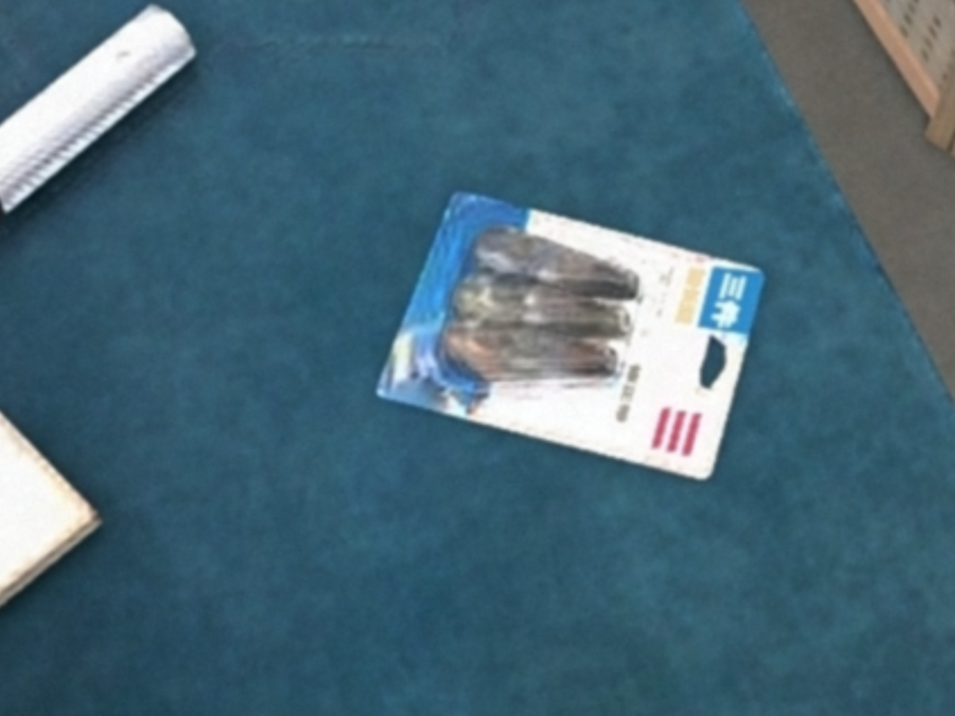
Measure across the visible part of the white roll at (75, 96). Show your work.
Physical size ~ 3.4 cm
Edges: (61, 78), (103, 131)
Size in the image = sqrt((103 - 61)**2 + (131 - 78)**2) = 68 px
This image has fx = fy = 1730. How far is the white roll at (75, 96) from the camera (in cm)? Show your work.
Distance = focal length * physical size / size in the image = 1730 * 3.4 / 68 = 86.5 cm
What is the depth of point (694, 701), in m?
0.790
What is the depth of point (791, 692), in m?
0.794
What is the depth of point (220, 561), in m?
0.811
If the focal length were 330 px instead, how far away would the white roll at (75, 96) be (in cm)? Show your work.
Distance = focal length * physical size / size in the image = 330 * 3.4 / 68 = 16.5 cm
